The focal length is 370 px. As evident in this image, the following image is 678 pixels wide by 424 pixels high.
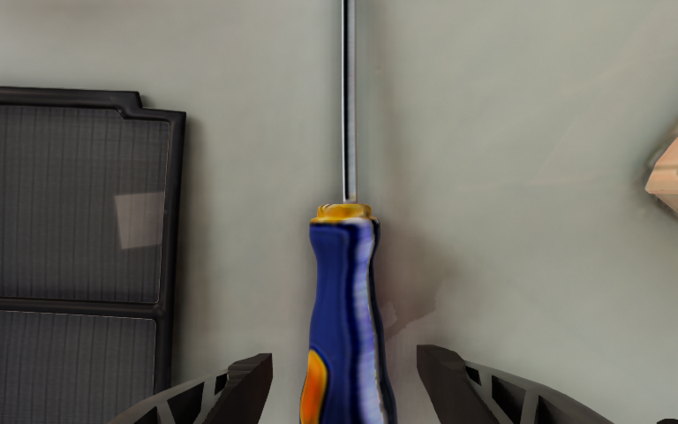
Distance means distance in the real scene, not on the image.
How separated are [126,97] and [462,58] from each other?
0.113m

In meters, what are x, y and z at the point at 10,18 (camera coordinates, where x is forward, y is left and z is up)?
(0.125, 0.110, 0.065)

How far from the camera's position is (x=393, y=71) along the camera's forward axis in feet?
0.413

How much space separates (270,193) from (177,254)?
39 mm

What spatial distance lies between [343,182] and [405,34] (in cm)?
5.5

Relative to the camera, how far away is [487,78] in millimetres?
126

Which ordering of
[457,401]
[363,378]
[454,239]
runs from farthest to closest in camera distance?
[454,239], [363,378], [457,401]

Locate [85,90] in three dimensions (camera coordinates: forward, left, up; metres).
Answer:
(0.124, 0.084, 0.040)

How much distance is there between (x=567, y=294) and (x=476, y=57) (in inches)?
3.48

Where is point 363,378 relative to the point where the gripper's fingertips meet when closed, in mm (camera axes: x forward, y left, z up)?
(-6, -5, 2)

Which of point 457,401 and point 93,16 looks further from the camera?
point 93,16

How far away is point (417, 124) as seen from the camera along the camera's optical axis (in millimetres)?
127

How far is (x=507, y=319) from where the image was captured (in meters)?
0.133

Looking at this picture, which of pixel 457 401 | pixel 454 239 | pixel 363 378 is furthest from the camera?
pixel 454 239

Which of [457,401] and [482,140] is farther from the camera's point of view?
[482,140]

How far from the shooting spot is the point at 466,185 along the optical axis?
0.129 meters

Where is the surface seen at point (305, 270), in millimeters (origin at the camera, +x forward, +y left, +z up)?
(132, 12, -21)

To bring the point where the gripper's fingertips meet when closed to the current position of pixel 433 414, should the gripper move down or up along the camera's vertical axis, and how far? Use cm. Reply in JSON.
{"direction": "down", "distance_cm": 2.4}

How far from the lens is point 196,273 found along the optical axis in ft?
0.433

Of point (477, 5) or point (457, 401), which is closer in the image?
point (457, 401)

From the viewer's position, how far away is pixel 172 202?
0.124 meters

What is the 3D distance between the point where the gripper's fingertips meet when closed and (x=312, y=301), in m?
0.028

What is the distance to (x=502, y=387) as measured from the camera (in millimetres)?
84

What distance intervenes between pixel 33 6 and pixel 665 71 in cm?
21.3

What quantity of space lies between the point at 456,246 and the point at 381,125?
4.9cm

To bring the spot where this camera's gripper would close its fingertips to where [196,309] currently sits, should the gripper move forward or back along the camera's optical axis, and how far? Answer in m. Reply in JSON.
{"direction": "forward", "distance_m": 0.019}

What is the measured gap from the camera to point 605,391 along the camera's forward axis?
0.135 metres
